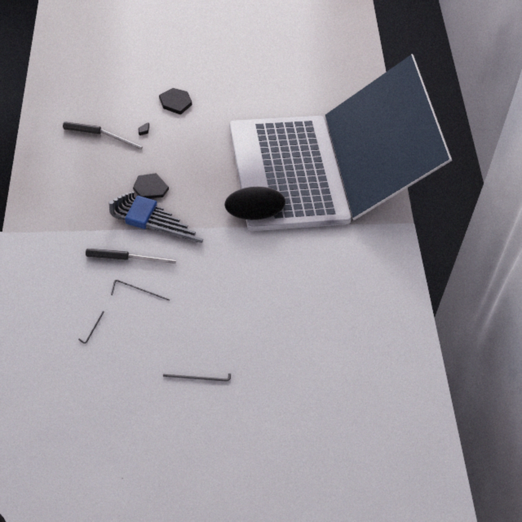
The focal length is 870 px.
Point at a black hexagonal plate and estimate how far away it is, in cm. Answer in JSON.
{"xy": [149, 189], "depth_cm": 149.5}
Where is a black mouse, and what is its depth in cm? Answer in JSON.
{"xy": [241, 208], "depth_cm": 144.3}
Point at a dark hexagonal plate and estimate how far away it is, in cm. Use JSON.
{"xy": [181, 101], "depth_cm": 161.8}
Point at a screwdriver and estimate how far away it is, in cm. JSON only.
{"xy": [105, 254], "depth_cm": 140.6}
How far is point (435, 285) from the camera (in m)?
2.272
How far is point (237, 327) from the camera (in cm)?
135.4
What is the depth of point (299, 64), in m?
1.706
